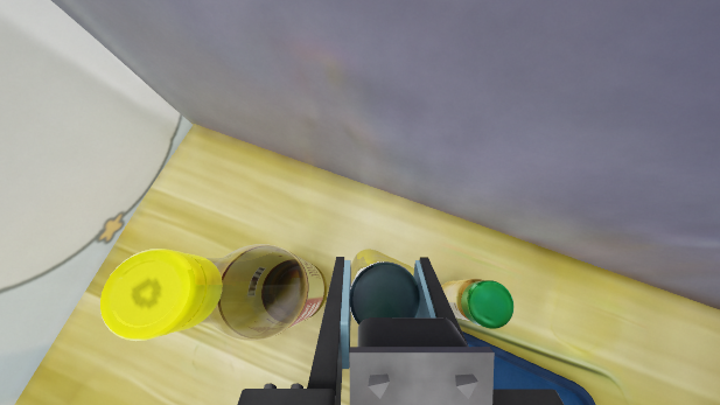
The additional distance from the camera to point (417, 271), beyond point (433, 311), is 2.3 centimetres.
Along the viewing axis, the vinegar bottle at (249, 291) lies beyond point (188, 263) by 4.1 centimetres.
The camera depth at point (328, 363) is 9.3 centimetres.
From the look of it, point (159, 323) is 8.8 centimetres from the camera.
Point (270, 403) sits 7.9 centimetres from the camera.
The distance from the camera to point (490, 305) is 22.3 centimetres.
